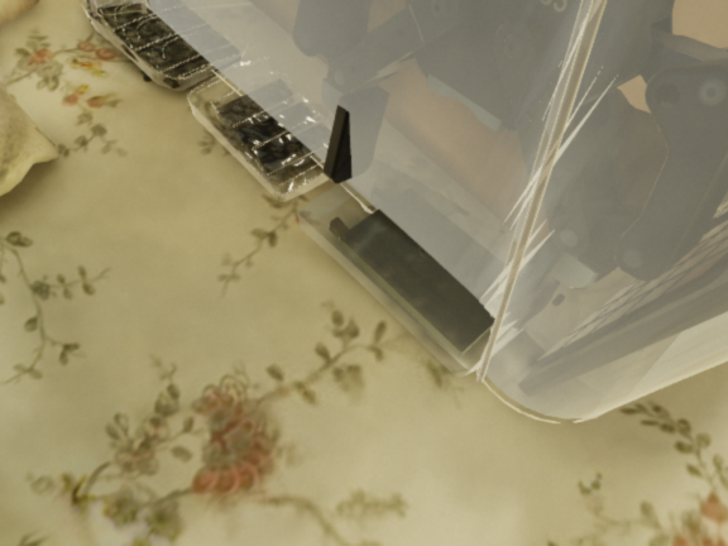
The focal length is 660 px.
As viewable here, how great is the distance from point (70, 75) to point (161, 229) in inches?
3.80

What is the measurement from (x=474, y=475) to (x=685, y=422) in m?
0.09

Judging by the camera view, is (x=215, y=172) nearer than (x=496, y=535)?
No

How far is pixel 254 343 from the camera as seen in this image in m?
0.25

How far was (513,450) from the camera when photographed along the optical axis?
0.24 metres

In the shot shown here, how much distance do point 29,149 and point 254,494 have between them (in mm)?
155

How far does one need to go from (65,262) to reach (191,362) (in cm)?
6.5

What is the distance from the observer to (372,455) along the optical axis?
0.23 metres

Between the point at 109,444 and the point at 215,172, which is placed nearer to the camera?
the point at 109,444

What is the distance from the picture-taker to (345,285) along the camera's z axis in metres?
0.26

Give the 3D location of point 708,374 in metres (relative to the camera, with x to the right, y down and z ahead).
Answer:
(0.136, 0.040, 0.271)

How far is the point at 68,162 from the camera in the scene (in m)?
0.27

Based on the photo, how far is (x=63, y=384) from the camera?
23.0 centimetres

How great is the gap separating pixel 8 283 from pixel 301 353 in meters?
0.11

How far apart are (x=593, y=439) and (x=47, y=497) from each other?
19.0 cm

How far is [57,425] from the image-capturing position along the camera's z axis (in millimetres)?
221

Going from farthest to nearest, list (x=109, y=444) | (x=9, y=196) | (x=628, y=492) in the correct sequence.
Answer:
(x=9, y=196) → (x=628, y=492) → (x=109, y=444)

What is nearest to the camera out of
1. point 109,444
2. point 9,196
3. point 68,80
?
point 109,444

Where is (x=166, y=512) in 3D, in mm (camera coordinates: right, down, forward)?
(-64, 77, 209)

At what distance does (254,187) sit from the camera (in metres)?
0.28

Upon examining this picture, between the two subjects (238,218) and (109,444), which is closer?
(109,444)

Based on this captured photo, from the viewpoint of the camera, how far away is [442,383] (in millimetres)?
247

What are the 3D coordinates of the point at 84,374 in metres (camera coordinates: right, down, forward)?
(-0.101, 0.037, 0.232)
